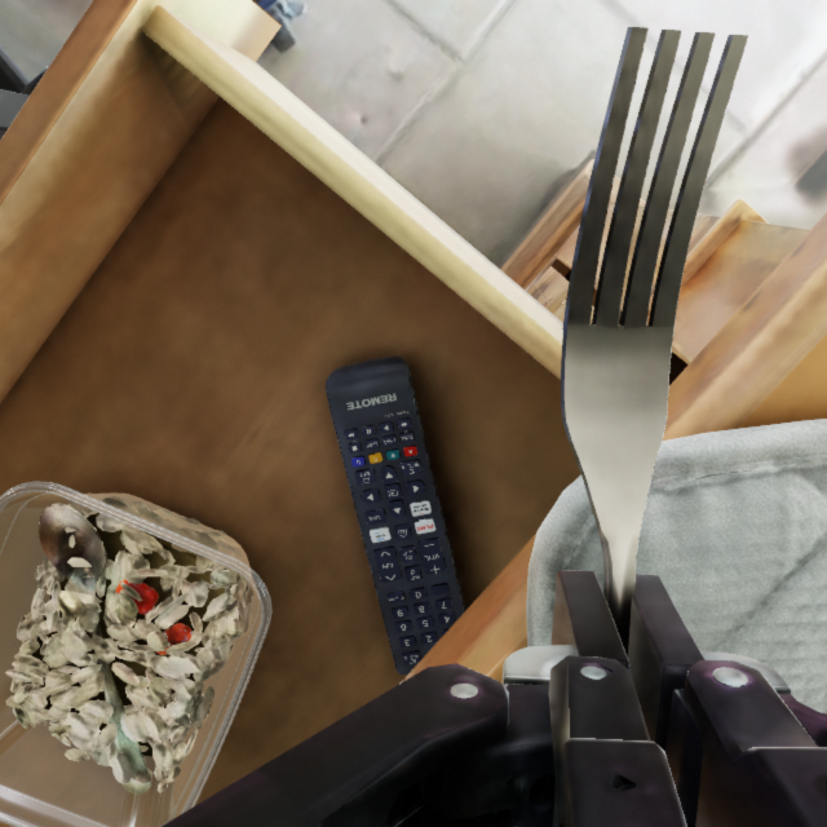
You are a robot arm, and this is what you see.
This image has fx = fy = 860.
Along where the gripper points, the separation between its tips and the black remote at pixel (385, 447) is twenty-seven centimetres.
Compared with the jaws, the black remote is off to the left.
